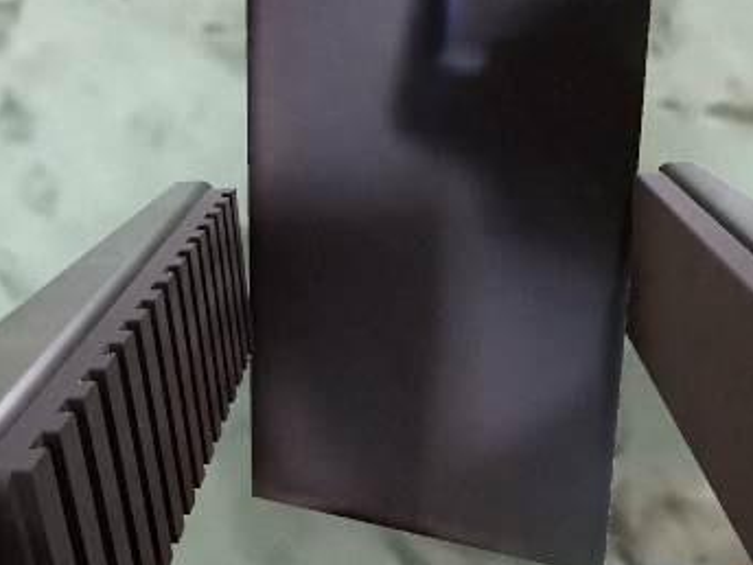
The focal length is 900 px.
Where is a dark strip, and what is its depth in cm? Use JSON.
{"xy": [379, 399], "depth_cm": 11.0}
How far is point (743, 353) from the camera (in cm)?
7.0
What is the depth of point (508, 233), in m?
0.11
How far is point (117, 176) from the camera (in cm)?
17.5
